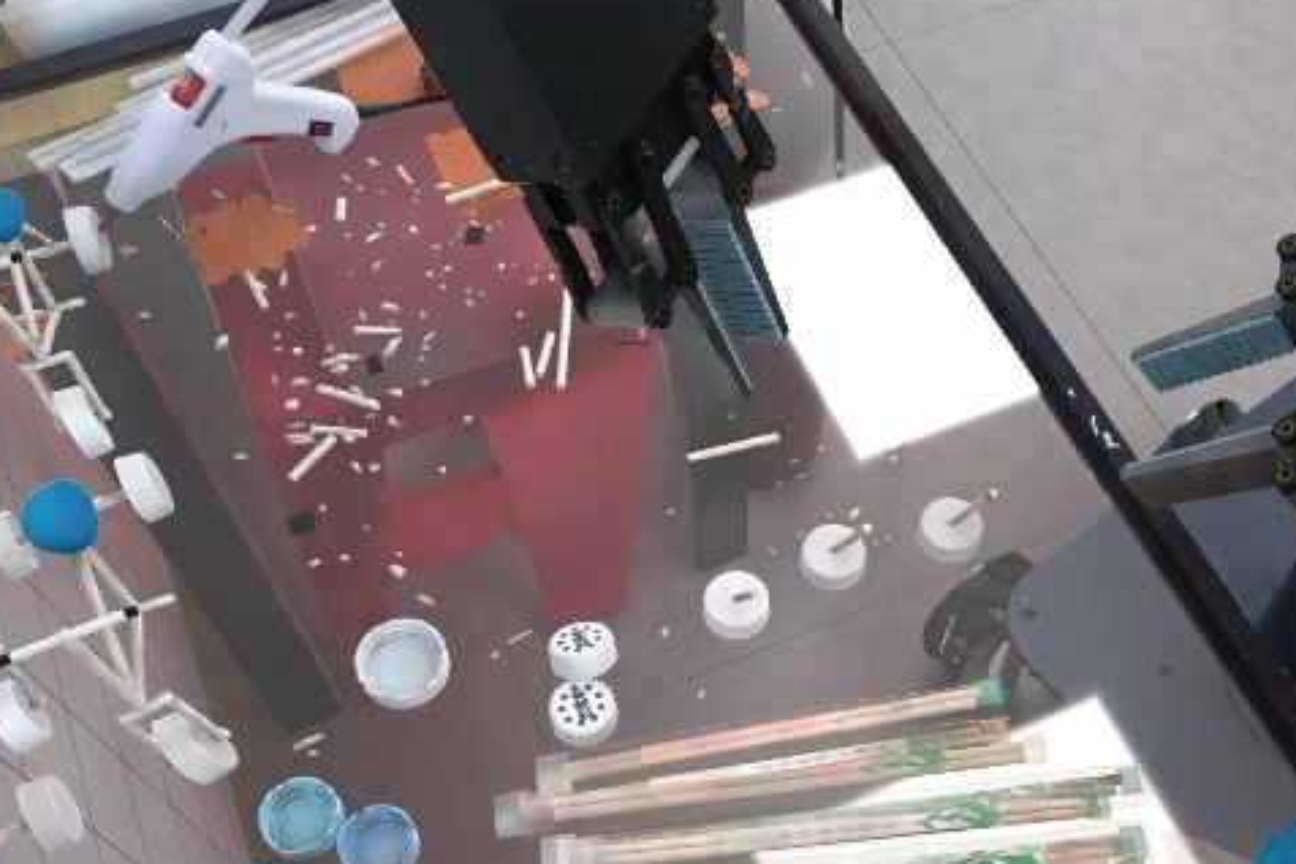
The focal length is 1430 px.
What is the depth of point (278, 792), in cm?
60.0
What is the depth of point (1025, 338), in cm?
72.4
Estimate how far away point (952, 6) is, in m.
2.04
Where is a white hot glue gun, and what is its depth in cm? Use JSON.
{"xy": [167, 139], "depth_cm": 71.6}
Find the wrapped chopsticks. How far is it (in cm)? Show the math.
Location: (824, 715)
Edges: (535, 775), (1007, 691)
Span in pixels = sqrt((1007 - 535)^2 + (775 - 691)^2) = 479 px
Physical span ≈ 20.9 cm
Depth = focal length * physical span / span in pixels = 1430 * 20.9 / 479 = 62.4 cm
